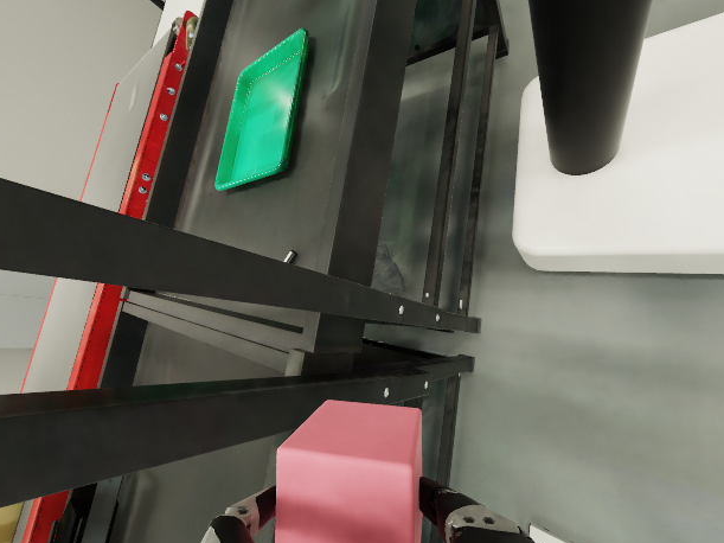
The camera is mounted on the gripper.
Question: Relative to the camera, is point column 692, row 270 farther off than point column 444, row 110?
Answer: no

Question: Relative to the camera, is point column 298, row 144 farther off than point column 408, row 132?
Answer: no

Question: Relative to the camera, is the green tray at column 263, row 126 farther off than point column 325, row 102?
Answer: yes

